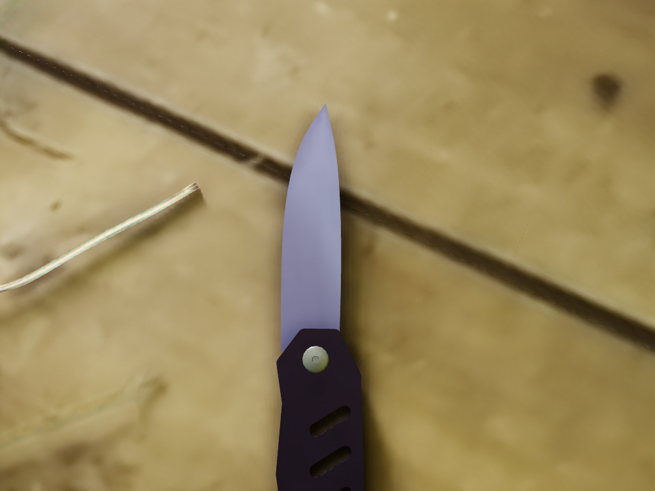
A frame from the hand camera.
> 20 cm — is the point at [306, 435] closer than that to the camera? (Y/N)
Y
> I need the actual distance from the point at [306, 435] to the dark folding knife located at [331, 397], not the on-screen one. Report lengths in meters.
0.008 m
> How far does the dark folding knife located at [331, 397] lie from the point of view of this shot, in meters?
0.100 m
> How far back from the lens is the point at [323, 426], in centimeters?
10.0 cm
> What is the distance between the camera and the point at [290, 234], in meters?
0.108 m
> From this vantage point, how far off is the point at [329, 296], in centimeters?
10.5 cm
